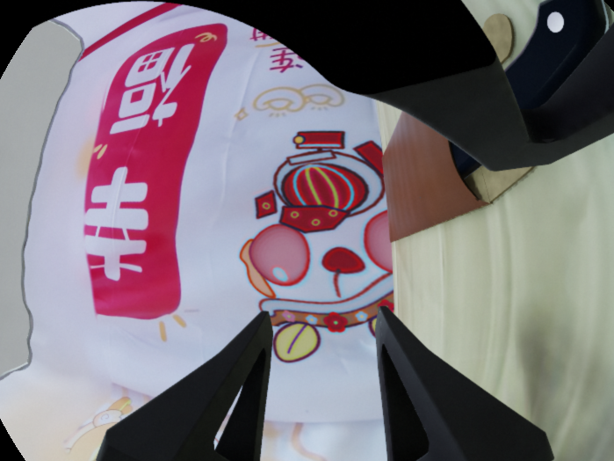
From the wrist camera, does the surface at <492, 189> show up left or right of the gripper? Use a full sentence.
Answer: To center on the surface at <492, 189>, the arm must translate right.
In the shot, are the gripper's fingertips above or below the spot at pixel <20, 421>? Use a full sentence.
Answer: In the shot, the gripper's fingertips are above the spot at pixel <20, 421>.
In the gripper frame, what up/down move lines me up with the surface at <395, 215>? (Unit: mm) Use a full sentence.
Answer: The gripper's vertical error to the surface at <395, 215>, expressed in its own frame, is 32 millimeters down.
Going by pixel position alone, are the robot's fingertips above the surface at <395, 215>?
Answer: No.
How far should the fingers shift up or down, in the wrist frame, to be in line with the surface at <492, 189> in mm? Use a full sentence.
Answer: In the end effector frame, the vertical misalignment between the approach axis and the surface at <492, 189> is 48 millimeters up.
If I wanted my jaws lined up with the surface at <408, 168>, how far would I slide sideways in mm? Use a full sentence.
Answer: Laterally, the surface at <408, 168> lies away from the gripper tips by 70 millimeters right.
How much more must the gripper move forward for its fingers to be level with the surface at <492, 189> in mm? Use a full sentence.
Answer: Moving straight along its axis, the tool tip reaches the level of the surface at <492, 189> after 30 millimeters.
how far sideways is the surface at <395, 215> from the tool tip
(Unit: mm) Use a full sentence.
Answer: With respect to the gripper tips, the lateral displacement of the surface at <395, 215> is 74 millimeters right.
